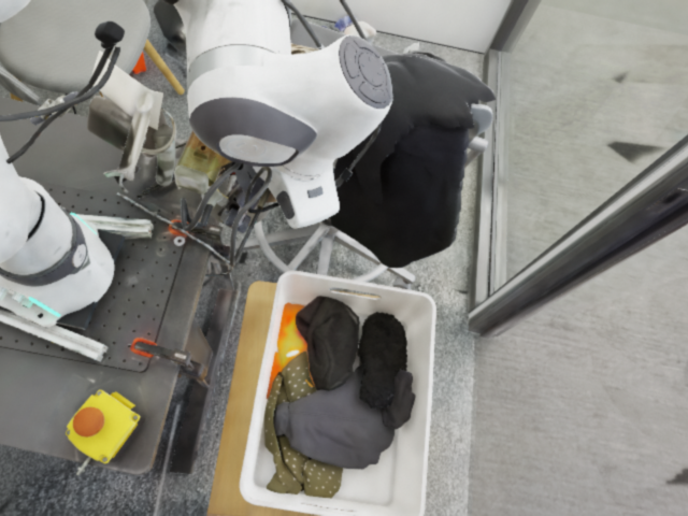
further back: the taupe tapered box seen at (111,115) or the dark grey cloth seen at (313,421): dark grey cloth
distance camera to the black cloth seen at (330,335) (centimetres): 92.7
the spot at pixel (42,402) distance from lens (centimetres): 75.3
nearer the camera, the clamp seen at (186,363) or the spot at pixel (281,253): clamp seen at (186,363)
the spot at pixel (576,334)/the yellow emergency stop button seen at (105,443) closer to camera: yellow emergency stop button seen at (105,443)
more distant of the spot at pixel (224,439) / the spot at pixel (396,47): spot at pixel (396,47)
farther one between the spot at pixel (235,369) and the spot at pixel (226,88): spot at pixel (235,369)
